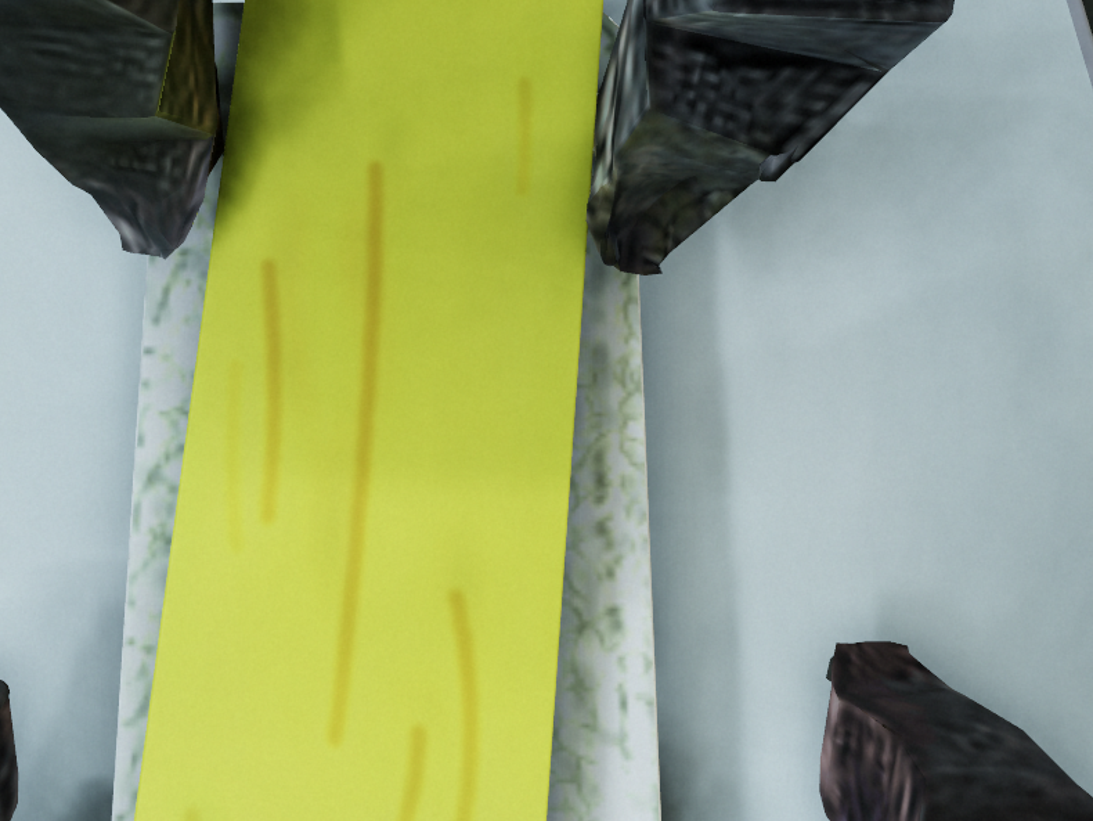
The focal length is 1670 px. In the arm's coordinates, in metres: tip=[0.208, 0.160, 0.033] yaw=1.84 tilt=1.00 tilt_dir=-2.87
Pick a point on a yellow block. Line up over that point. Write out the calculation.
Yellow block: pixel (399, 112)
Going straight down, the gripper lands at: (419, 696)
Gap right in the image ≈ -0.001 m
Gap up in the image ≈ 0.037 m
Image right, in the arm's axes = (cos(yaw), sin(yaw)) = (cos(1.84), sin(1.84)) = (-0.266, 0.964)
Image up, in the arm's axes = (-sin(yaw), cos(yaw)) = (-0.964, -0.266)
Move = gap right * image right + gap up * image up = -0.001 * (-0.266, 0.964) + 0.037 * (-0.964, -0.266) = (-0.035, -0.011) m
Target = tip + move = (0.208, 0.160) + (-0.035, -0.011) = (0.173, 0.149) m
Length of the move = sqrt((-0.035)^2 + (-0.011)^2) = 0.037 m
Already lined up (within 0.02 m)? 0.037 >= 0.02, so no
